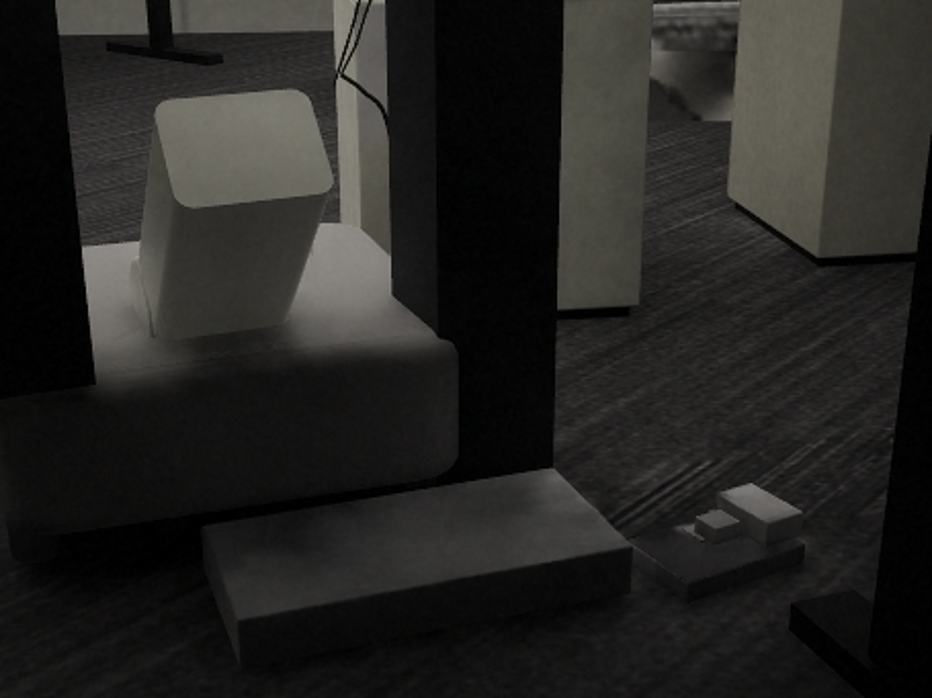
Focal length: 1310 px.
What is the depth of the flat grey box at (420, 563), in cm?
131.0
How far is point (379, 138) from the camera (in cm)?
193.3
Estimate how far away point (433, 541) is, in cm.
131.3
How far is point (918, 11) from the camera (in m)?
2.135
